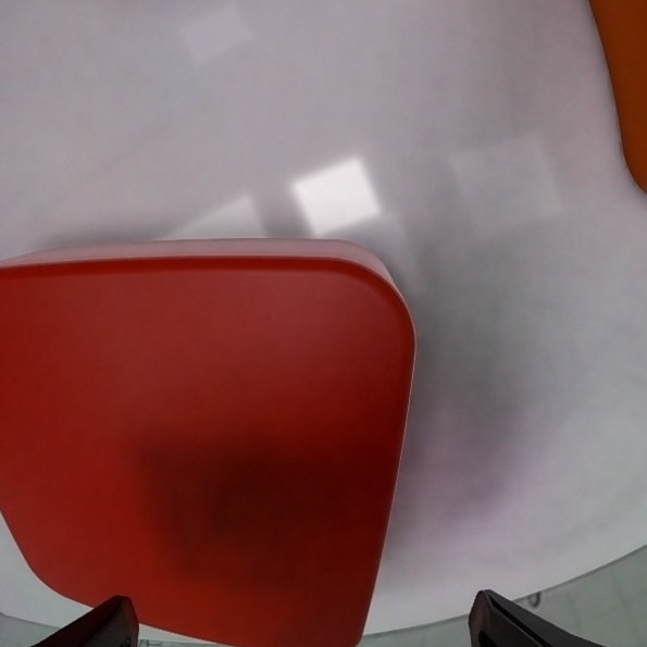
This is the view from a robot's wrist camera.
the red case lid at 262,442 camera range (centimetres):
10.9
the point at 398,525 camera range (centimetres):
19.2
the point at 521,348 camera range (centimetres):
16.1
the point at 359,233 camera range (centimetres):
15.4
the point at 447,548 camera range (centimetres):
19.5
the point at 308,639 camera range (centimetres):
13.8
